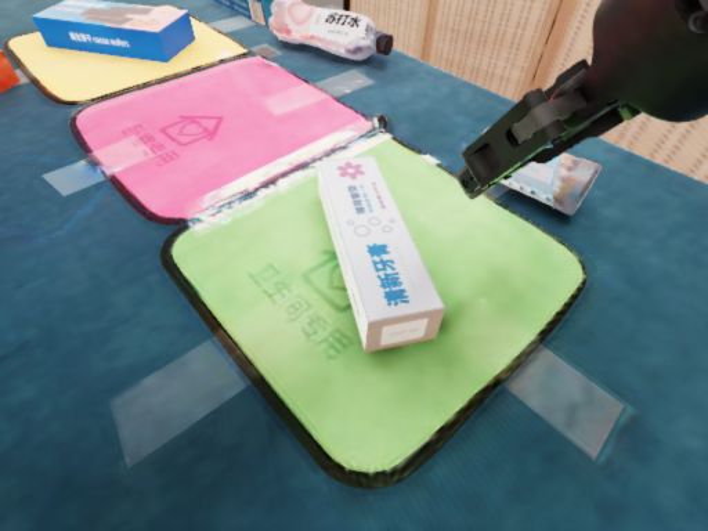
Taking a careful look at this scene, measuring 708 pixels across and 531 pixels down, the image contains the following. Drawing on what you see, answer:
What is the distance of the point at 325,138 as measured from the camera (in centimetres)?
49.3

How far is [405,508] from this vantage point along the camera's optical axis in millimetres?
241

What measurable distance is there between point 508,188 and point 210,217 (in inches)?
12.42

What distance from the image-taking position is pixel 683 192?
448 mm

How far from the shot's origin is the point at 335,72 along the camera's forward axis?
0.622 m

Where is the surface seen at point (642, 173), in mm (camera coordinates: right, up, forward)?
(335, 107, 470)

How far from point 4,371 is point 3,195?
0.727 ft

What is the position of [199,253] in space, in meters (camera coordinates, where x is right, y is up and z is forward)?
(-0.139, 0.011, 0.366)

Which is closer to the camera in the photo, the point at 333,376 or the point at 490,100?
the point at 333,376

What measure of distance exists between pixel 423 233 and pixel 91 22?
1.983ft

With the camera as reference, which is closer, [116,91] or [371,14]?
[116,91]

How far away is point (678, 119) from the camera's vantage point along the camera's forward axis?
184 millimetres

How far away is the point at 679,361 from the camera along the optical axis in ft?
1.017

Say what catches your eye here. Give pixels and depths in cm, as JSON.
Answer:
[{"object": "pink mat", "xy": [194, 151], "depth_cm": 47.0}, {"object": "long white box", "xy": [358, 187], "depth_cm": 36.9}, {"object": "clear drink bottle", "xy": [325, 28], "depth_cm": 62.2}, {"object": "green mat", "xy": [383, 419], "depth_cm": 27.2}, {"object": "yellow mat", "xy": [112, 73], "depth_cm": 59.3}]

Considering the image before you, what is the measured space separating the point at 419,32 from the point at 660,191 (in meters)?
1.092

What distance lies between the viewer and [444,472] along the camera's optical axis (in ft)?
0.834

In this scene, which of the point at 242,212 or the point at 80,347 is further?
the point at 242,212

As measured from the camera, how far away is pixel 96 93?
0.554m
